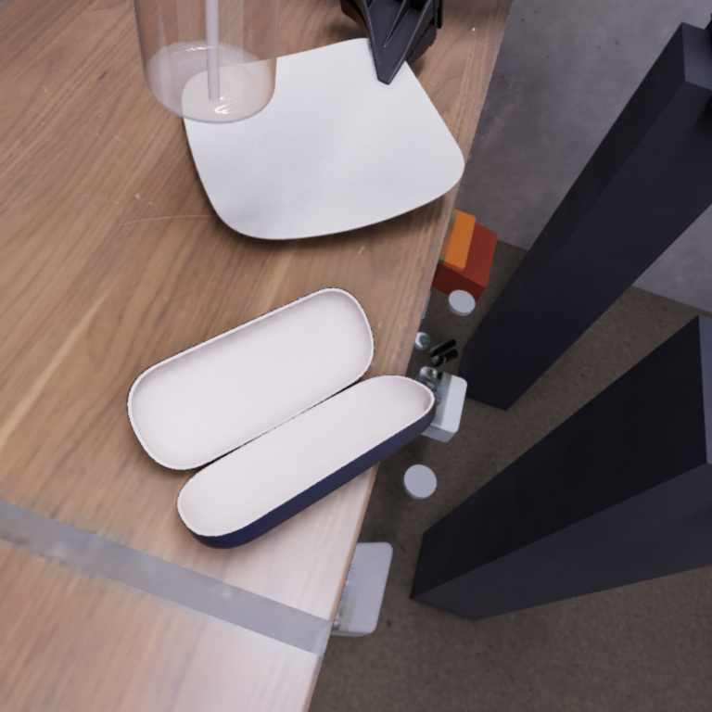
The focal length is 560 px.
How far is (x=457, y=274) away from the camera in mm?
1484

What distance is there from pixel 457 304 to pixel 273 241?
74.7 centimetres

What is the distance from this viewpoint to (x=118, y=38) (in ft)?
1.726

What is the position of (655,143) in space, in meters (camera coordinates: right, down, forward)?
(0.396, -0.281, 0.740)

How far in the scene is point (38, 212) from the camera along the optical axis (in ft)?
1.359

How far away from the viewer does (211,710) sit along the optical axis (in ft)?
0.931

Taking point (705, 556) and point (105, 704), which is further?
point (705, 556)

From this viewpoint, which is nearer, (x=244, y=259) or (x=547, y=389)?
(x=244, y=259)

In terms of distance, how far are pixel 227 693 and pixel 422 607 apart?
94.6 centimetres

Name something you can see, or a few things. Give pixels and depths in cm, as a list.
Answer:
- glasses case (303, 363): 37.9 cm
- white plate (373, 152): 48.1 cm

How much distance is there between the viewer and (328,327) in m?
0.386

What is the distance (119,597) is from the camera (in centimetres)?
30.1

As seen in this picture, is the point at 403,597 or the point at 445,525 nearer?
the point at 445,525

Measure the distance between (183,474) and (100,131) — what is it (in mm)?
306

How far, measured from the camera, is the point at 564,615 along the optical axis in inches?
46.80

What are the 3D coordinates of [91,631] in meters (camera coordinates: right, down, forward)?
(-0.138, 0.144, 0.291)

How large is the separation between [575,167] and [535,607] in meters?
1.065

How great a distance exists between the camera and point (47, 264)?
1.293 feet
